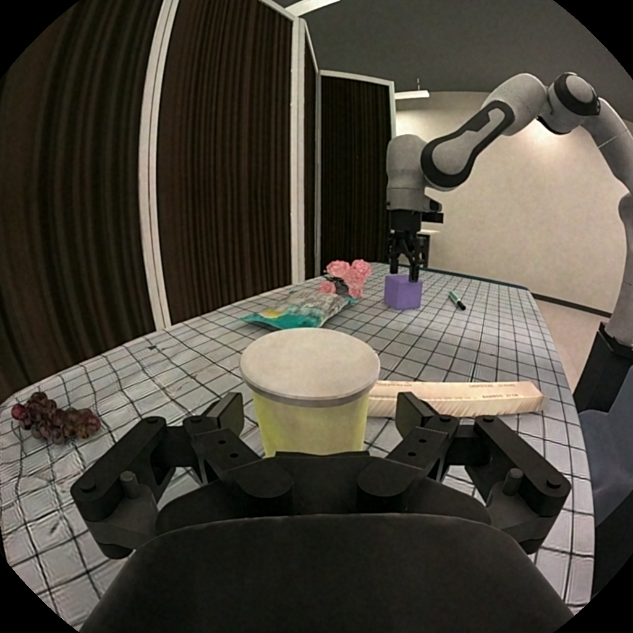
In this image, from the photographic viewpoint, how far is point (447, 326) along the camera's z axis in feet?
1.725

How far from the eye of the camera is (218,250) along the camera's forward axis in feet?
2.226

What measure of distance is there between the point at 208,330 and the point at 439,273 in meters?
0.909

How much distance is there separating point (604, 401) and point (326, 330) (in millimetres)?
796

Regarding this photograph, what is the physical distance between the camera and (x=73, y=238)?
1.142 ft

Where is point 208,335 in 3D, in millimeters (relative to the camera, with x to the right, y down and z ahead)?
(-206, 37, 493)

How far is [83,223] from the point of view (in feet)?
1.175

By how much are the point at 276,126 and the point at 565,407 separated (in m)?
1.003

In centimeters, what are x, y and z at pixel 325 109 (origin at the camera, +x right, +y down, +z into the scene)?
(4.8, -110.2, 116.2)

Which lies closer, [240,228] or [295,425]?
[295,425]

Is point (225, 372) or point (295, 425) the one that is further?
point (225, 372)

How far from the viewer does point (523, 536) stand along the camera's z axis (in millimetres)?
41

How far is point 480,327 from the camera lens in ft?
1.692

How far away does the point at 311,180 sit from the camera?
1130 mm

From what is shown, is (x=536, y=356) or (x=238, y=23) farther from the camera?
(x=238, y=23)

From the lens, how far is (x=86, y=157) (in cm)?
31.8

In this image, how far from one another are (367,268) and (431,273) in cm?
48.8
